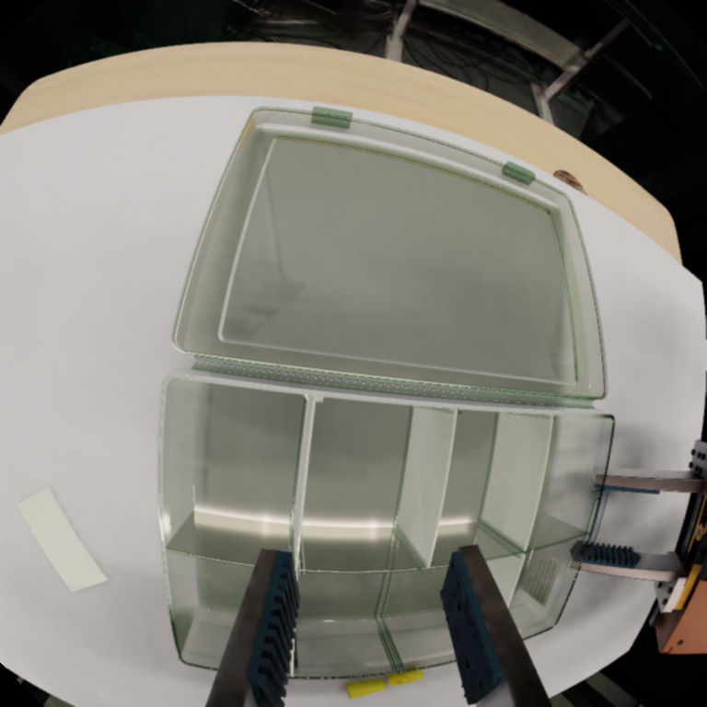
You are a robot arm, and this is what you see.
Is the yellow foam earplug at pixel column 356, row 692 further away from the camera than the surface at column 295, row 625?
Answer: Yes
Distance of the surface at column 617, row 475 from camera < 200 mm?
Answer: Yes
Depth of the divider at pixel column 418, row 527 from the viewer?
Answer: 116 mm
